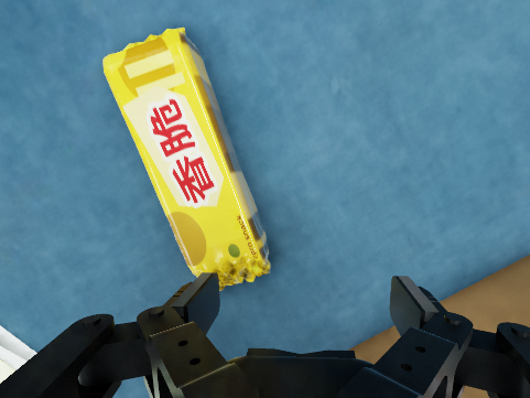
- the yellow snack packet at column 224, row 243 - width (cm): 6.3
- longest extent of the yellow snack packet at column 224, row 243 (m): 0.178
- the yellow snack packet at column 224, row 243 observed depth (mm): 215
